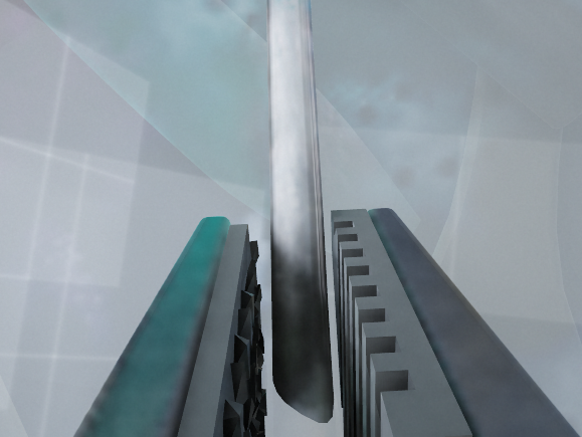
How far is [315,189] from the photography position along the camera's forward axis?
0.061 m

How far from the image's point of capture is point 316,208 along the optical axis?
0.061 m

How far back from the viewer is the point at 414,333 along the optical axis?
39 millimetres

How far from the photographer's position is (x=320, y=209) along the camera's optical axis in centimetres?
6.2

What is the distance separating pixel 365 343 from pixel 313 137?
1.11 inches

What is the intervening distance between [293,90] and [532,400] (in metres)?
0.040

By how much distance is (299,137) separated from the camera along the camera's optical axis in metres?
0.061

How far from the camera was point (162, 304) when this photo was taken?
0.045 meters

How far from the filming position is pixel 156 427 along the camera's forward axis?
0.031 metres

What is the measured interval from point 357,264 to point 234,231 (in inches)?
0.67

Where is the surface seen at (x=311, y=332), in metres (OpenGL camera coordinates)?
(0.002, -0.012, -0.063)

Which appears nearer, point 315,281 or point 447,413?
point 447,413

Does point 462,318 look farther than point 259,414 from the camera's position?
No

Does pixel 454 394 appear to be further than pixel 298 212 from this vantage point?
No

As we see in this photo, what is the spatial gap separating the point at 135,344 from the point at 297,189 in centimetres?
2.8

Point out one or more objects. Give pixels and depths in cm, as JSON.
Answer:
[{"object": "cutlery", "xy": [306, 233], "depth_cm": 6.2}]

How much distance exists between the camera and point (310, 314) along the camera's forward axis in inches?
2.47

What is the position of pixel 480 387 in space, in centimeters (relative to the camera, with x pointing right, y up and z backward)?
(1.1, -1.0, -3.3)
